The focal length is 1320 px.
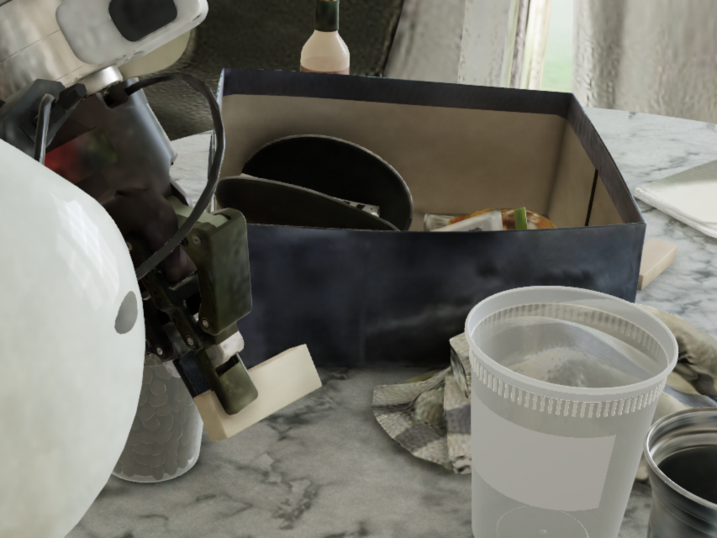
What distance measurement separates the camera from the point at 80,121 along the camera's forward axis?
2.054ft

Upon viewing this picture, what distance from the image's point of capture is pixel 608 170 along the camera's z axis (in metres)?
1.029

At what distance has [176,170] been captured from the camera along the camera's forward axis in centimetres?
126.4

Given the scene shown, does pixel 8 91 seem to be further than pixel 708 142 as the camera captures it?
No

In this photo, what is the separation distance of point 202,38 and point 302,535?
1.833 m

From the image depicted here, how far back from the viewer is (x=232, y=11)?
248.5 cm

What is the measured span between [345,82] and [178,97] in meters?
1.206

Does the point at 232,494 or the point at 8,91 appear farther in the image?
the point at 232,494

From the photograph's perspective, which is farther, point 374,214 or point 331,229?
point 374,214

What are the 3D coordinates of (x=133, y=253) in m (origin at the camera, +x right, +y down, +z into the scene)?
(-0.112, -0.008, 0.651)

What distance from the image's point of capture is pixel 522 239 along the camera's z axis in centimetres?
90.1

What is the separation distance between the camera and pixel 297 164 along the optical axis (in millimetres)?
1142

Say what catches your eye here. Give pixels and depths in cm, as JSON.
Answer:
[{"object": "translucent plastic tub", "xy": [576, 376], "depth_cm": 79.9}]

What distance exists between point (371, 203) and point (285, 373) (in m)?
0.430

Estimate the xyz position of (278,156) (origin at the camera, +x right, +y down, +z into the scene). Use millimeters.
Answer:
(-69, -97, 1141)

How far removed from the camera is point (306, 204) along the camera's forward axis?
103.5 centimetres

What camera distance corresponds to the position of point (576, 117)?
1134 mm

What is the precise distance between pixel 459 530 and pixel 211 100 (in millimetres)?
359
